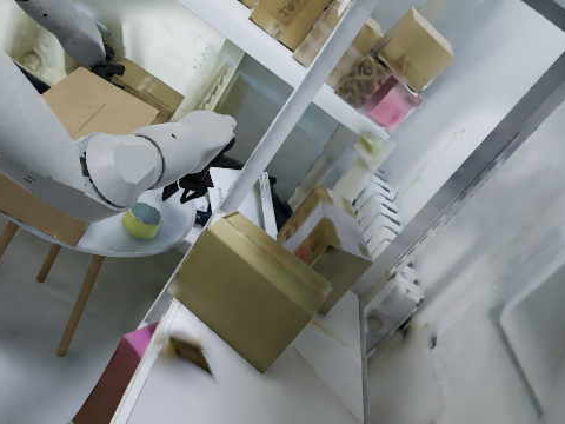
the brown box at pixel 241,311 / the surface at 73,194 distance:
11.3 in
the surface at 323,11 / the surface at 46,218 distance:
32.7 in
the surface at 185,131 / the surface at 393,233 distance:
28.7 in
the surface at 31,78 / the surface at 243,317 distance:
52.8 in
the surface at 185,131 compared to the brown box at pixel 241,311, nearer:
the brown box at pixel 241,311
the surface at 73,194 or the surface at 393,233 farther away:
the surface at 393,233
